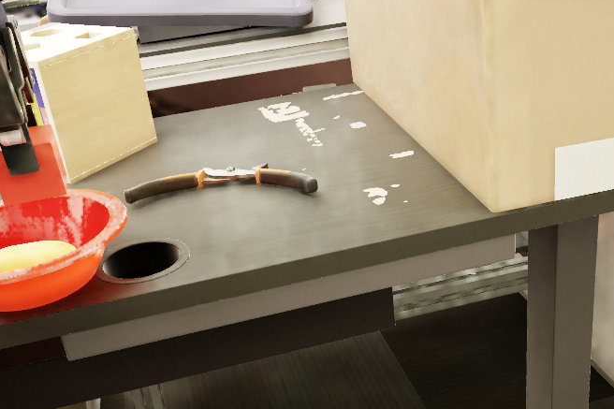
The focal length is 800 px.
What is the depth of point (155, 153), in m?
0.962
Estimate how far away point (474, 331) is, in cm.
186.2
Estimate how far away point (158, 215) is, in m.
0.798
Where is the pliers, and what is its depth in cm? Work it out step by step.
Pixel: (283, 180)
Edge pixels: (132, 187), (309, 176)
Size in the image = √((309 - 132)² + (187 - 176)²) = 177 px
True size ≈ 18.4 cm
Distance = focal length · true size / size in the image = 800 · 18.4 / 177 = 83.2 cm
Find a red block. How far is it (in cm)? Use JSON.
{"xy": [37, 183], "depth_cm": 62.2}
